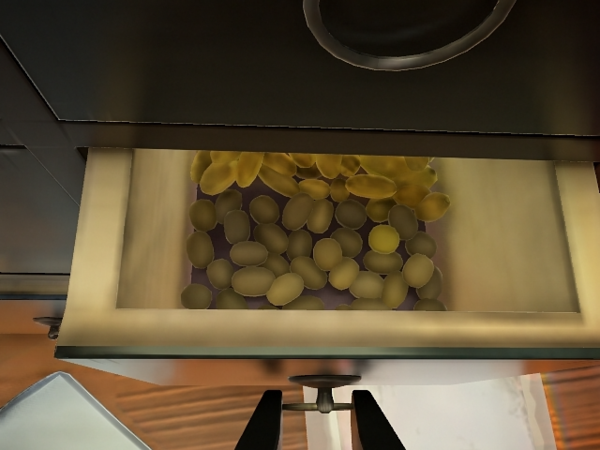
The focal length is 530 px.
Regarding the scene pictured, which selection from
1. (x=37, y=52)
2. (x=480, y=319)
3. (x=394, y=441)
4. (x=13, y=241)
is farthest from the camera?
(x=13, y=241)

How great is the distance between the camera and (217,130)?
0.081 meters

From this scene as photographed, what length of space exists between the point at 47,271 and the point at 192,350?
0.106 metres

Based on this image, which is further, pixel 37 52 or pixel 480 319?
pixel 480 319

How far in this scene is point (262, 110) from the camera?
7.4 cm

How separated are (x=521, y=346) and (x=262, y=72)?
56mm

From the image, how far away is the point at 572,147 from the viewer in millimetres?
86

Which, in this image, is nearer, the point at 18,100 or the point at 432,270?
the point at 18,100

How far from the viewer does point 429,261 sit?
0.143 metres

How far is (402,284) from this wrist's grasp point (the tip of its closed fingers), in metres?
0.040

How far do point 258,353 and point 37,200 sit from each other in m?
0.061

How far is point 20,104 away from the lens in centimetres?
7.4

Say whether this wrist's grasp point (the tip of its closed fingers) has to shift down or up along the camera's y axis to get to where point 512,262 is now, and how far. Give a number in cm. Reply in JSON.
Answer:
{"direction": "up", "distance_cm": 3.6}

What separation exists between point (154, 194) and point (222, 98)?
0.130 ft

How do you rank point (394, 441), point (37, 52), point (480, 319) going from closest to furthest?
1. point (37, 52)
2. point (480, 319)
3. point (394, 441)

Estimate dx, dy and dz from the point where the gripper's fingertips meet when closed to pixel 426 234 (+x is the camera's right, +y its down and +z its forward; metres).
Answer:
(0.032, -0.041, 0.018)

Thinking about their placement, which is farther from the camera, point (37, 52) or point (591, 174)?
point (591, 174)

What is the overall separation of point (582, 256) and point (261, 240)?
82 mm

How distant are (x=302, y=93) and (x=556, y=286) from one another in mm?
56

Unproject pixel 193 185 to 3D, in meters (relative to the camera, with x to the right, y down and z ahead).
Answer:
(-0.033, -0.012, 0.162)

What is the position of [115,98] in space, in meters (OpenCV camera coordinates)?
(-0.025, -0.017, 0.071)

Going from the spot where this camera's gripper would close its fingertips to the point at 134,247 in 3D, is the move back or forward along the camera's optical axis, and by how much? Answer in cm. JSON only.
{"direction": "back", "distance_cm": 4.0}

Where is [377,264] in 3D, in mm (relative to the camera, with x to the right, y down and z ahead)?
(21, 11, 145)

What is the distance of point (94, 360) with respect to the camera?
3.09 inches

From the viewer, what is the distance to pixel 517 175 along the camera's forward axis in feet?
0.347

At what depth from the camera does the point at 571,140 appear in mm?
84

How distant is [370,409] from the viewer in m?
0.118
